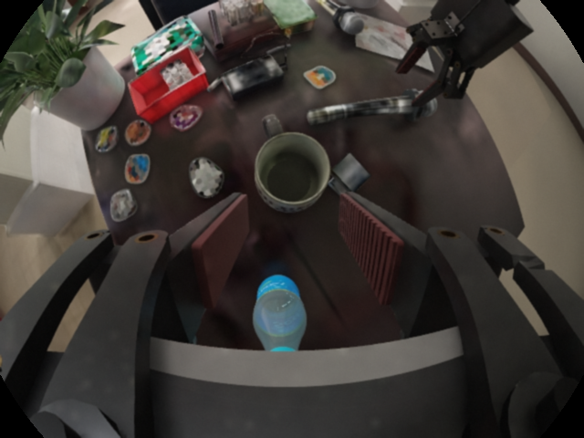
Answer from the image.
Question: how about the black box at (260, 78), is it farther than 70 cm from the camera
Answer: No.

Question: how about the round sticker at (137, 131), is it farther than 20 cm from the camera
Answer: Yes.

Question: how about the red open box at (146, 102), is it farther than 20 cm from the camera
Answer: Yes.

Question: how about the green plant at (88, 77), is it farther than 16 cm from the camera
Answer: Yes.

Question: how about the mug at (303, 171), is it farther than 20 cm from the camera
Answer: Yes.

